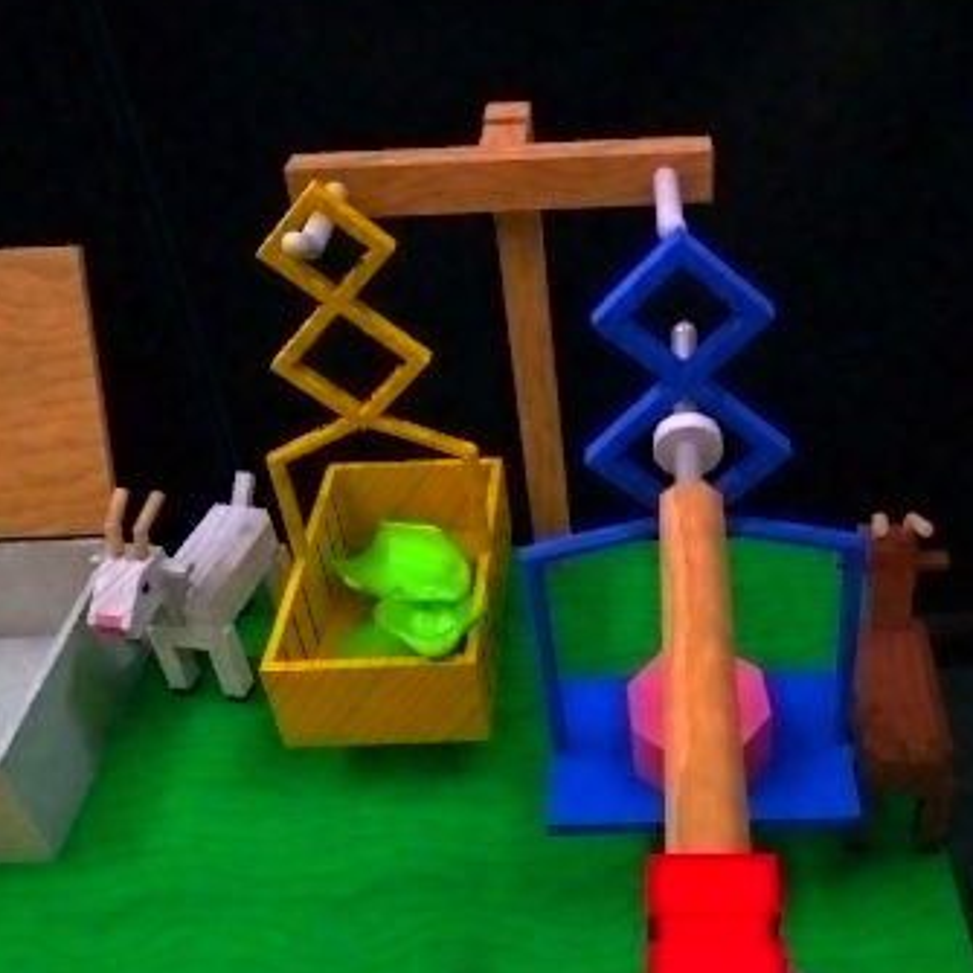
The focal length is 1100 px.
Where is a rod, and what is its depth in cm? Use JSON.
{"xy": [710, 957], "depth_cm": 12.7}
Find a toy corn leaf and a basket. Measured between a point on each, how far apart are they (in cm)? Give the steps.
Toy corn leaf: at (445, 567), depth ≈ 34.7 cm
Basket: at (442, 686), depth ≈ 29.9 cm
Gap in the image plane ≈ 2.9 cm
Depth gap = 34.7 - 29.9 = 4.8 cm
Total distance = √(gap in the image plane² + depth gap²) = √(2.9² + 4.8²) = 5.6 cm
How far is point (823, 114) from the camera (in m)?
0.410
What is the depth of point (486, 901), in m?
0.292
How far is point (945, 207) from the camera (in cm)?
43.3
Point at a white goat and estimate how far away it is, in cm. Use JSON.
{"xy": [219, 556], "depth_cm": 33.9}
